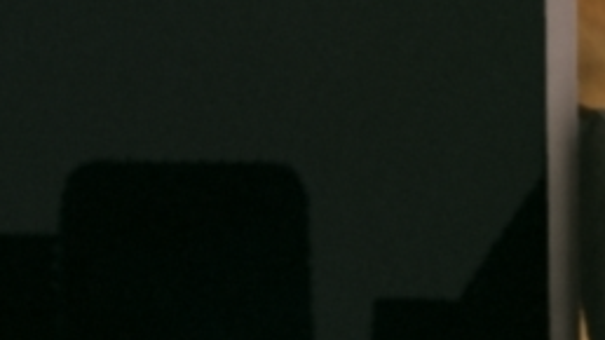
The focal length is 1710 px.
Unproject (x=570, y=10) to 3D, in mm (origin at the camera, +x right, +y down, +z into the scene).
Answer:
(23, -14, 146)

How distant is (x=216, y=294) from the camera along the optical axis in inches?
5.52

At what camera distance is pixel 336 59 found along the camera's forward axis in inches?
5.61

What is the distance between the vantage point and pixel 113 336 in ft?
0.456

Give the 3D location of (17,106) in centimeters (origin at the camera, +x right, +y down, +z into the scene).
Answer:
(-2.3, -0.5, 14.0)

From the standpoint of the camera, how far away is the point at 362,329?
141mm

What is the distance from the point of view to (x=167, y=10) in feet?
0.464

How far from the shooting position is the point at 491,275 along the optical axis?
142 millimetres

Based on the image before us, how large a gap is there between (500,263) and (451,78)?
0.016 metres

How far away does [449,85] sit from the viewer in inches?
5.64

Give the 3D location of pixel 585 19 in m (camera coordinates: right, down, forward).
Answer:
(0.054, -0.029, 0.328)

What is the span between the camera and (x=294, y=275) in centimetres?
14.1

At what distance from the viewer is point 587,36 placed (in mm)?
330
